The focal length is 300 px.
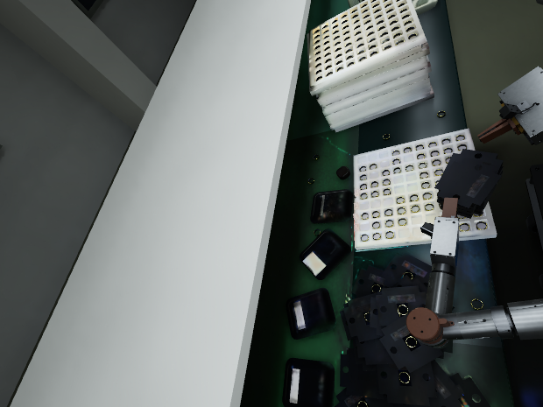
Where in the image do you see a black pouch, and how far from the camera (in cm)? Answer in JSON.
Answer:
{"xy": [334, 249], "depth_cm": 86.2}

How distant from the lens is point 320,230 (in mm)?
944

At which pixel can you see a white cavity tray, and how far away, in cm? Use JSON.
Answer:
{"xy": [380, 203], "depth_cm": 87.3}

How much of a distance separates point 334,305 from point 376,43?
793 millimetres

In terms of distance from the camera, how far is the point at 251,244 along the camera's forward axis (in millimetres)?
422

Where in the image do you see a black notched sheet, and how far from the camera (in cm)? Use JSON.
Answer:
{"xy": [475, 182], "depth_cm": 67.4}

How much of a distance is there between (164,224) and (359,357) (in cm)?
55.7

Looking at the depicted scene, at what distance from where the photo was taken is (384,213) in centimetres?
85.9

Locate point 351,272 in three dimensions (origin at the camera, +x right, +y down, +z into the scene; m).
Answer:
(0.230, 0.200, 0.833)

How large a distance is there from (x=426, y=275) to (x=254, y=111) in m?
0.573

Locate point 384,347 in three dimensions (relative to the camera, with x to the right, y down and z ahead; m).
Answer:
(0.272, 0.348, 0.684)

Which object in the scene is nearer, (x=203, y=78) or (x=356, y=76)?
(x=203, y=78)

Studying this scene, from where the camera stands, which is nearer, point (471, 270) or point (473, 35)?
point (471, 270)

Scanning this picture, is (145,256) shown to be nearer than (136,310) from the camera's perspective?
No

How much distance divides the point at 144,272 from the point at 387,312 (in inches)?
22.03

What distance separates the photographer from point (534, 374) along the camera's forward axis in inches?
41.83

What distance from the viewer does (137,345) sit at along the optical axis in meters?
0.435

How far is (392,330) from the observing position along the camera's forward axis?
68.2 centimetres

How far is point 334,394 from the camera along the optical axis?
0.700 meters

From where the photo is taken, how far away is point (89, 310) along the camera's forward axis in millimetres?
533
